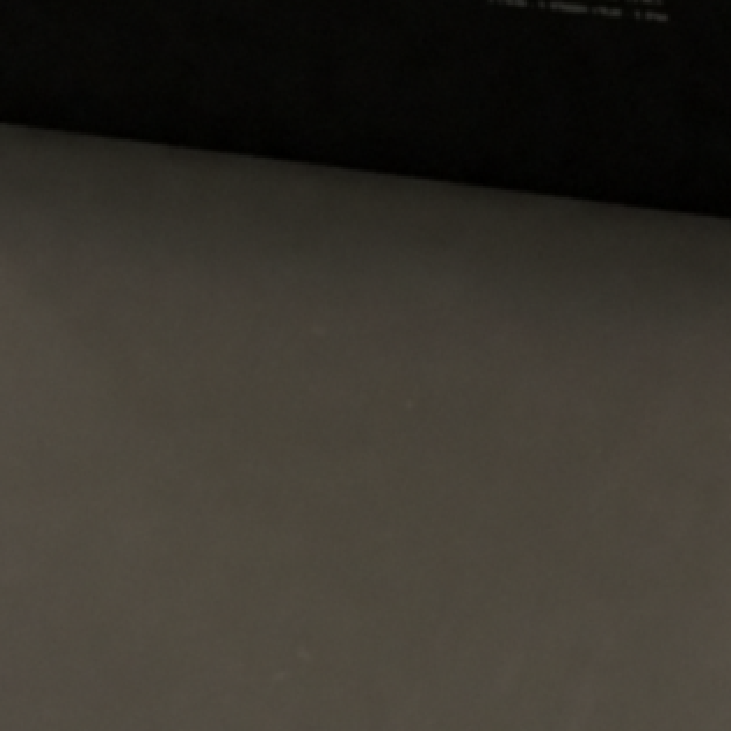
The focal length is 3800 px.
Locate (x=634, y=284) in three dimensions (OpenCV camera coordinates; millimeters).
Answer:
(55, -17, 775)

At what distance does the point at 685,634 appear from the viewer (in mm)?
722

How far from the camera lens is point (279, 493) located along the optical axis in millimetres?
745

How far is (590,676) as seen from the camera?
0.717 meters

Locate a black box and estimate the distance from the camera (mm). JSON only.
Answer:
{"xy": [286, 70], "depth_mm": 775}

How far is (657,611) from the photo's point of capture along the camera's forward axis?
2.380 ft

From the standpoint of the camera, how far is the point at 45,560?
73.7 centimetres

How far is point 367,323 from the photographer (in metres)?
0.771

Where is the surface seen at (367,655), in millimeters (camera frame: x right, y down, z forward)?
(0, 55, 721)

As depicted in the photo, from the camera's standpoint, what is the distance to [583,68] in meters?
0.756

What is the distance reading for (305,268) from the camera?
78.1 centimetres

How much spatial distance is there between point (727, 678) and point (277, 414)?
107 millimetres

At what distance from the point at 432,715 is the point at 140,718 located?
0.055 metres

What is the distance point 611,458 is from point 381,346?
0.176 feet
